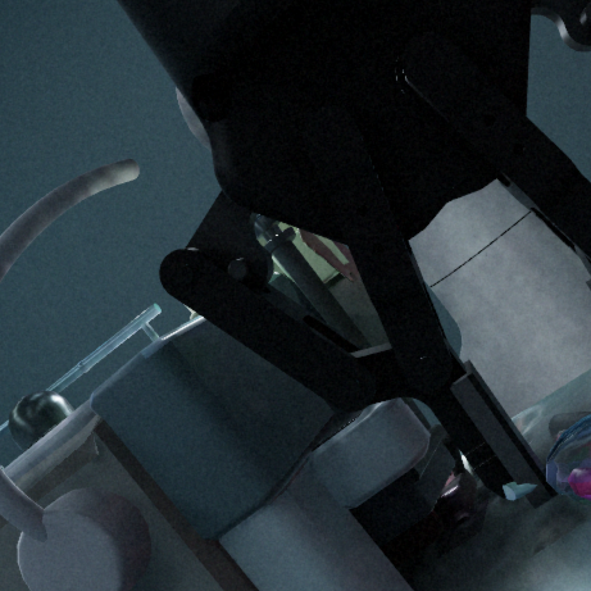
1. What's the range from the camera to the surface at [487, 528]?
0.326 m
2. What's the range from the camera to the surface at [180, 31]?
0.221 m
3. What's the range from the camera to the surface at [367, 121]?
0.232 m
